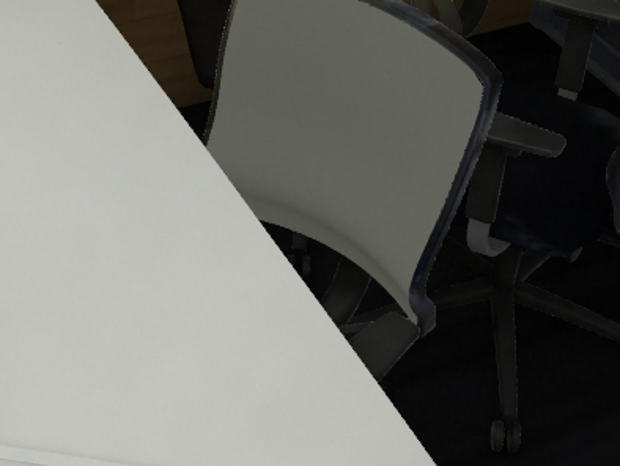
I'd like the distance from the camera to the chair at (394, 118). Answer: 2.27 m
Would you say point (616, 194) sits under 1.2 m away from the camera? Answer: No
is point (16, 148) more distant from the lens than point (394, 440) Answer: Yes
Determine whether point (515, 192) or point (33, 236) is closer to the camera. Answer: Point (33, 236)
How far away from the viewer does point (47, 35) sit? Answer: 2.58 m
